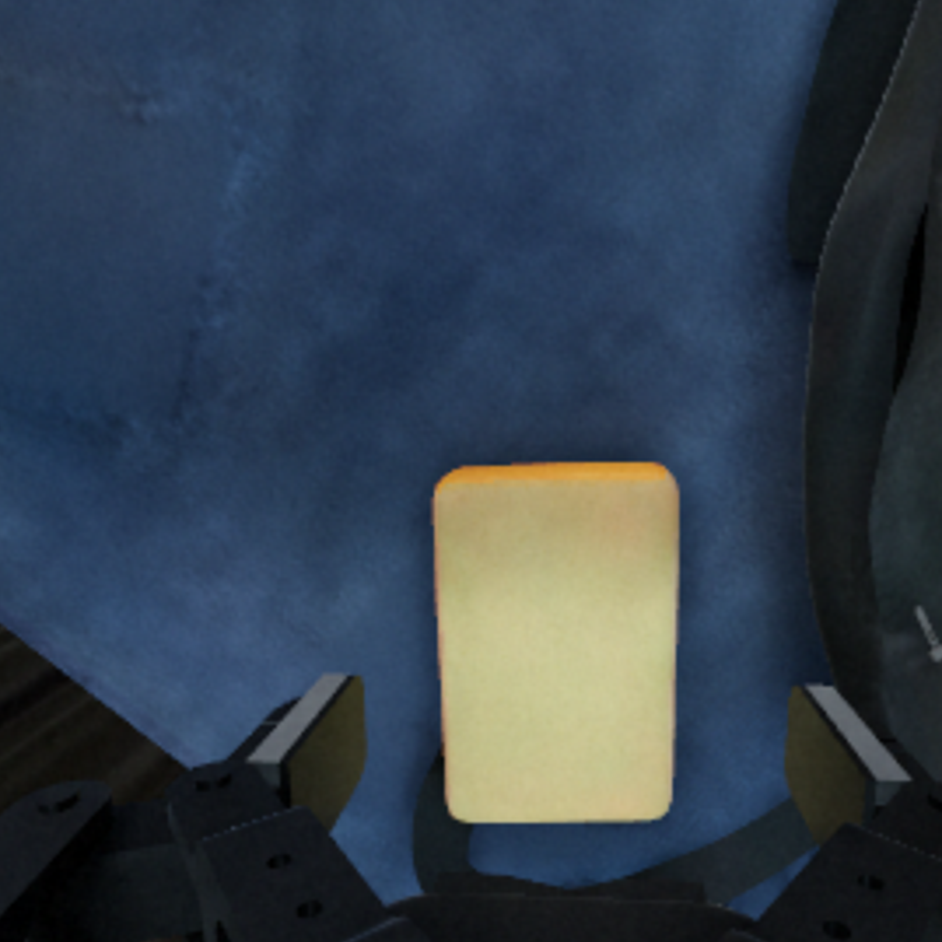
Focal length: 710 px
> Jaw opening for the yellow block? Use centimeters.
Maybe 6.9 centimeters.
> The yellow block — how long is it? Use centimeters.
Probably 10.9 centimeters.
